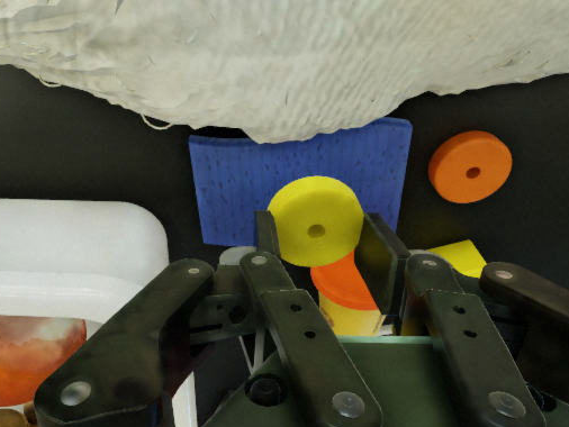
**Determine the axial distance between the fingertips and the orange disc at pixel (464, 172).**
roughly 5.4 centimeters

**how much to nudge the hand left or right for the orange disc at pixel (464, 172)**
right by 8.4 centimeters

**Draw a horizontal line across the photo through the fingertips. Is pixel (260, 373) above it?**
no

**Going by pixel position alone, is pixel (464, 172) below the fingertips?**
no

